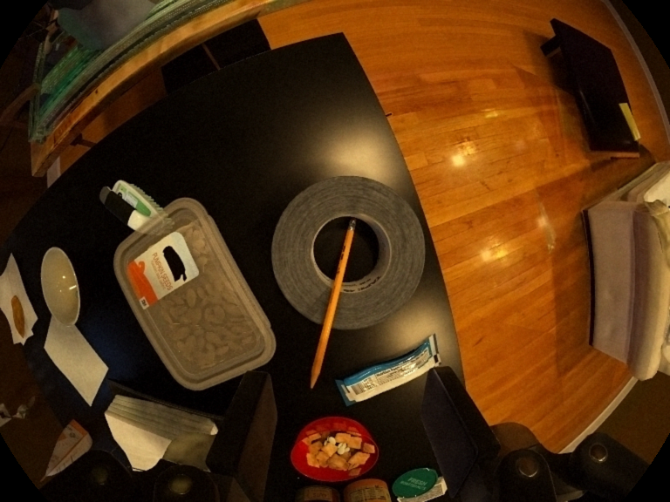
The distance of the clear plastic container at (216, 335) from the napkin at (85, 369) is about 36.8 centimetres.
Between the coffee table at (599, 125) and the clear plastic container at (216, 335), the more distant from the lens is the coffee table.
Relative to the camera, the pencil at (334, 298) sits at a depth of 24.6 centimetres.
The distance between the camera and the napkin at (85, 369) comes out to 29.1 centimetres.
